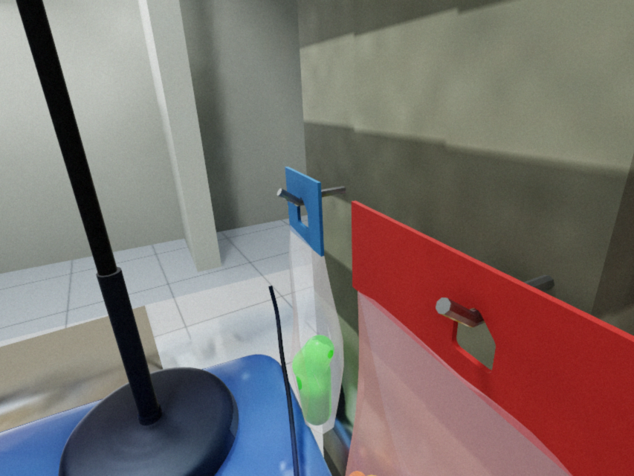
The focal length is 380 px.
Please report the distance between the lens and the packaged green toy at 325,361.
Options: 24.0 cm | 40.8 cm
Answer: 24.0 cm
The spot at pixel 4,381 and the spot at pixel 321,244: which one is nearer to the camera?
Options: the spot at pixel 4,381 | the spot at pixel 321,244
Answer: the spot at pixel 321,244
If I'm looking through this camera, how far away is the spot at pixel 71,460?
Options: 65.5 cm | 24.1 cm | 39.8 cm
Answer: 24.1 cm
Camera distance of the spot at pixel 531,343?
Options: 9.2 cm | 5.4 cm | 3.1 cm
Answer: 9.2 cm
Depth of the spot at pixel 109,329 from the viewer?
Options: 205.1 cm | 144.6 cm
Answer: 144.6 cm
